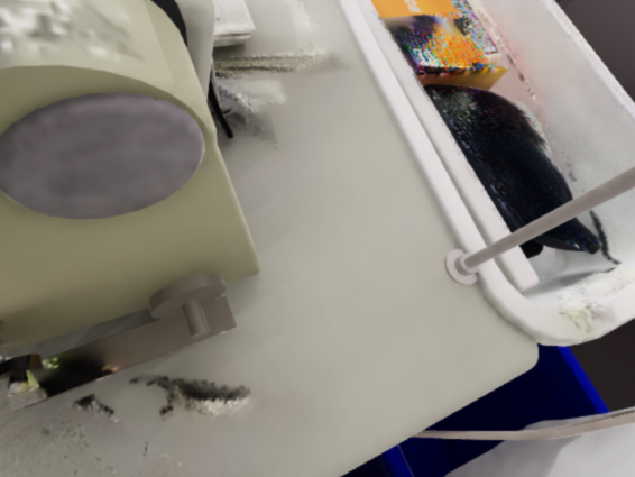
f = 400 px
Operator: When you look at this picture and think about how far things are from the camera, which would you say is nearer, the spot at pixel (576, 459) or the white rectangular block @ (236, 11)?
Robot: white rectangular block @ (236, 11)
Operator: Checking: how far is the spot at pixel (104, 10) from my camera right now in m? Digits only.
Robot: 0.095
Operator: Range to the spot at pixel (508, 471) in m? Digits only.
Robot: 0.478
Operator: Give the depth of the spot at pixel (45, 39) relative to the camera. I need it in m. Digits only.
Robot: 0.081
Operator: Tell me how far it is between the white rectangular block @ (236, 11) and the spot at pixel (104, 10). I need it in m. Digits only.
Robot: 0.293
Operator: Which one is closer up, the spot at pixel (157, 148) or the spot at pixel (152, 230)?
Robot: spot at pixel (157, 148)
